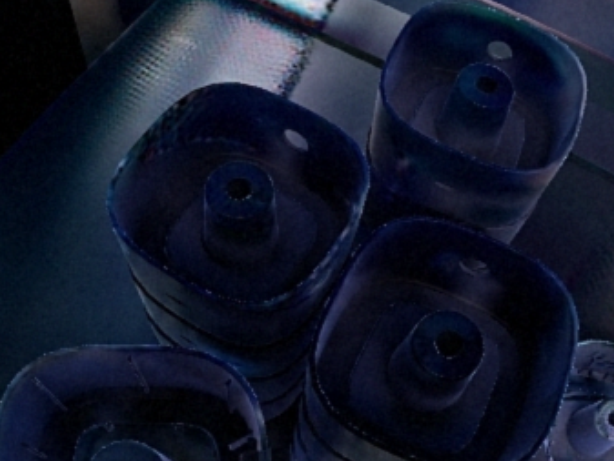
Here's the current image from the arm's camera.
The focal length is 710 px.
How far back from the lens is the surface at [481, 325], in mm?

264

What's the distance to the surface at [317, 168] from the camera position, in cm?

27.9

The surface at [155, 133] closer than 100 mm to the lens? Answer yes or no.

no

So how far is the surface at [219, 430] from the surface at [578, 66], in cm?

20.1

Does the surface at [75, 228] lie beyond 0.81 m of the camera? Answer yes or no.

no

